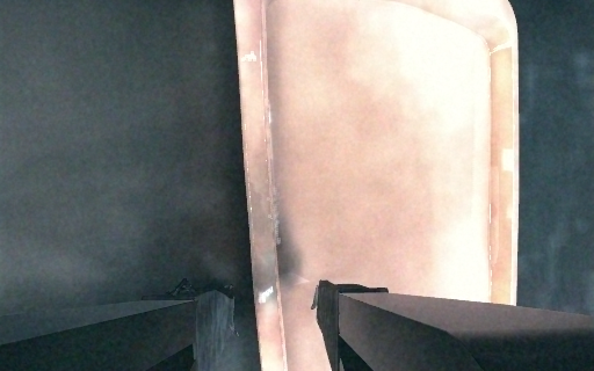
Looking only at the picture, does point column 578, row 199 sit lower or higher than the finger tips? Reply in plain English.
In the picture, point column 578, row 199 appears higher than the finger tips.
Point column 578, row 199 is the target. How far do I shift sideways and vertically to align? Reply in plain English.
Needs 220 mm to the right and 17 mm up to point at point column 578, row 199.
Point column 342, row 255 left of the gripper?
No
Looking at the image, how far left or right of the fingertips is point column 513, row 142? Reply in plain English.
119 mm to the right.
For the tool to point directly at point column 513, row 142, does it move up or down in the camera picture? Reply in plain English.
Looks like up.
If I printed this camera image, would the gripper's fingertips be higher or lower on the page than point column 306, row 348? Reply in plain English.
The gripper's fingertips are higher in the camera image.
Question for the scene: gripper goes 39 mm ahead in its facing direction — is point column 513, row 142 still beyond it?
Yes
